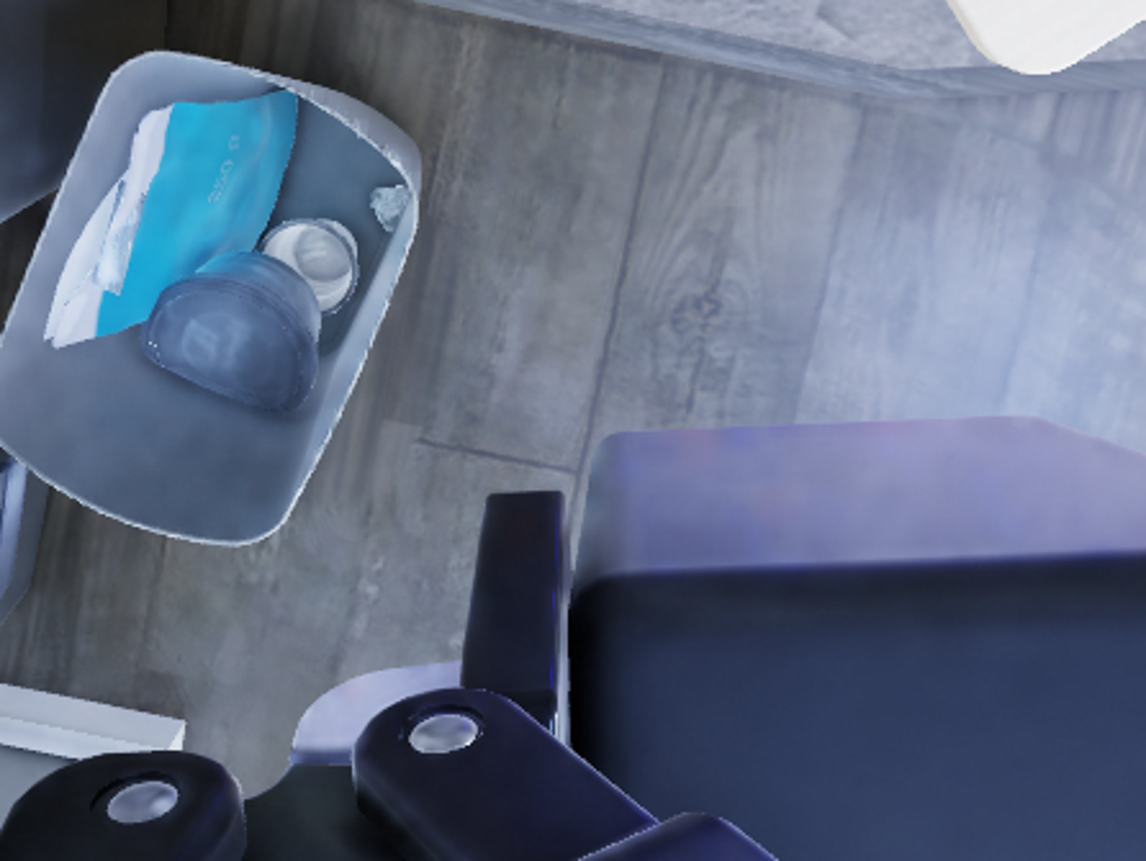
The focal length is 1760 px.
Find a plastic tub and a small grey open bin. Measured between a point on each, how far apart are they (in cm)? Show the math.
Plastic tub: at (247, 312), depth ≈ 119.3 cm
Small grey open bin: at (201, 445), depth ≈ 117.1 cm
Difference across the image ≈ 9.2 cm
Depth difference = 119.3 - 117.1 = 2.2 cm
Straight-line distance = √(difference across the image² + depth difference²) = √(9.2² + 2.2²) = 9.5 cm
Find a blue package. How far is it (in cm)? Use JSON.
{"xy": [122, 268], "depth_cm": 111.2}
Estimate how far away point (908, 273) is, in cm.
134.1
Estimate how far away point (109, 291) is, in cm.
115.0
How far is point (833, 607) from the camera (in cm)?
14.2
